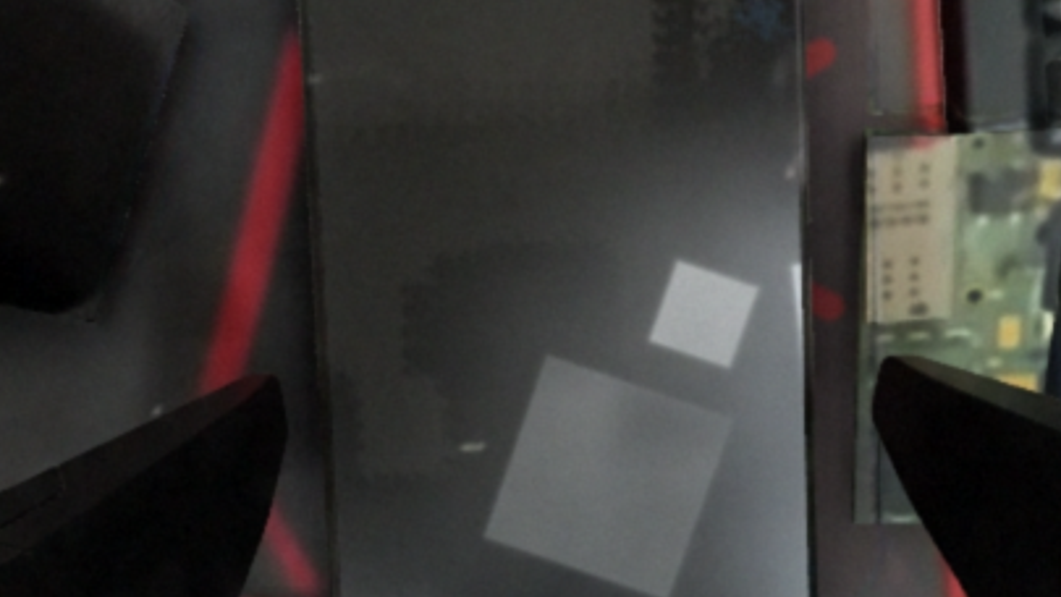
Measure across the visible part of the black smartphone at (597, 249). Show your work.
Actual span ≈ 7.6 cm
Edges: (312, 256), (809, 245)
Span in the image = √((809 − 312)² + (256 − 245)²) = 497 px
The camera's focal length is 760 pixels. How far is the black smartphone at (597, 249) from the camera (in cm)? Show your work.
Depth = focal length × actual span / span in the image = 760 × 7.6 / 497 = 11.6 cm
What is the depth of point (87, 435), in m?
0.124
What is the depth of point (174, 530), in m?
0.080
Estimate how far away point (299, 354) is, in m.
0.125
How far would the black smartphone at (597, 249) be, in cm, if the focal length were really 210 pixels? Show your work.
Depth = focal length × actual span / span in the image = 210 × 7.6 / 497 = 3.2 cm
